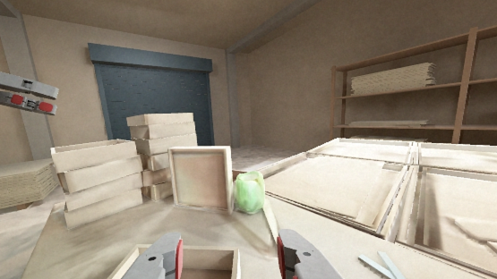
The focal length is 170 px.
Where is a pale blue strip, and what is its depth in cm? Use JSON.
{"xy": [389, 264], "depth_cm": 29.8}
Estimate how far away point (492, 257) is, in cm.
33.8
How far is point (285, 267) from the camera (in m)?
0.147
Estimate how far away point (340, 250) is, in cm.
34.8
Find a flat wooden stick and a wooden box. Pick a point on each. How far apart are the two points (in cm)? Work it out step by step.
Flat wooden stick: at (267, 207), depth ≈ 51.0 cm
Wooden box: at (210, 184), depth ≈ 52.1 cm
Difference across the image ≈ 18.7 cm
Depth difference = 52.1 − 51.0 = 1.1 cm
Straight-line distance = √(difference across the image² + depth difference²) = √(18.7² + 1.1²) = 18.7 cm
